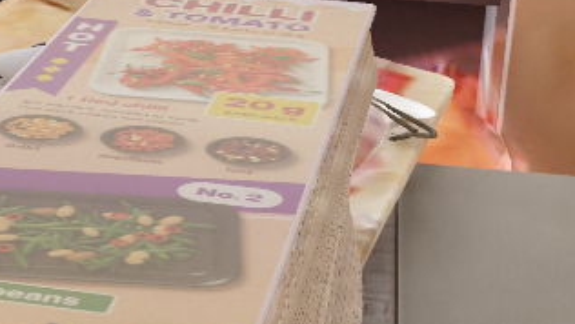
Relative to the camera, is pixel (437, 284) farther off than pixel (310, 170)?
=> yes
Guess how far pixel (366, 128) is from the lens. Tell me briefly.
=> In camera coordinates, pixel (366, 128) has a depth of 48.5 in.
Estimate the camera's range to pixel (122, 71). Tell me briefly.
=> The camera depth at pixel (122, 71) is 28.6 in.
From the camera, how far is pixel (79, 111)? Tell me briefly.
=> The z-distance from the camera to pixel (79, 111) is 26.5 in.
